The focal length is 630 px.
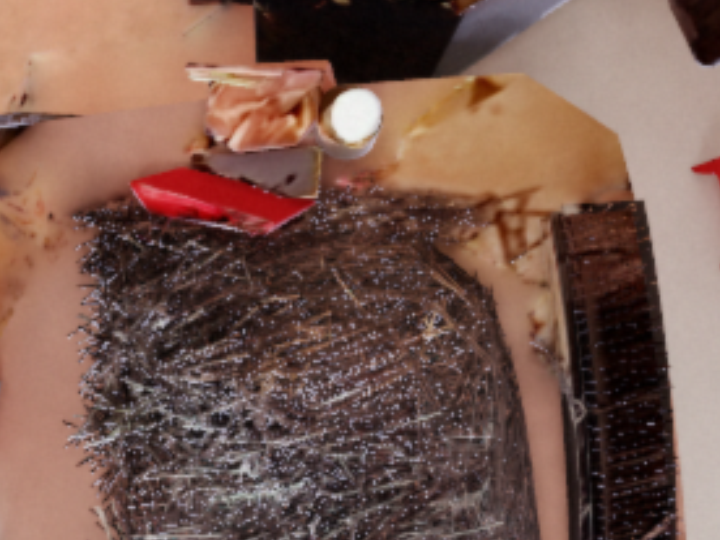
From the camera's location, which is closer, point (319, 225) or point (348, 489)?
point (348, 489)

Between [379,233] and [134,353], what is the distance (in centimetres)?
37.8

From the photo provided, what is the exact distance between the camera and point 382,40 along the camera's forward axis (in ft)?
4.074

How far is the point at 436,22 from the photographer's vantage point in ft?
3.721

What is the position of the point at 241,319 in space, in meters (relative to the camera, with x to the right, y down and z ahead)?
(-0.139, 0.059, 0.731)

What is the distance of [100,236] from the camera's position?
82.9 centimetres

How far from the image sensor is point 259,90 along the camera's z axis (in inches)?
33.83

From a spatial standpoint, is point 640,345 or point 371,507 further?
point 640,345

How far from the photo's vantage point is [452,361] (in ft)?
2.705

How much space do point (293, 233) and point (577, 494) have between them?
0.563 meters

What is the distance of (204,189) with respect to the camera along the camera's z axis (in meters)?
0.828

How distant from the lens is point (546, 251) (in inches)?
36.21

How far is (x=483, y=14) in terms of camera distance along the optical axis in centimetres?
118.1

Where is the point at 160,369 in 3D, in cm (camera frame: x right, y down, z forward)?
(-23.9, 12.3, 72.9)

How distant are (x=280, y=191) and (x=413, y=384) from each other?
0.320 metres

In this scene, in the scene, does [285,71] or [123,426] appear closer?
[123,426]

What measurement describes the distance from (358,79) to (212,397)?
963mm

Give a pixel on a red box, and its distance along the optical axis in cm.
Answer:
(207,207), 81.0 cm
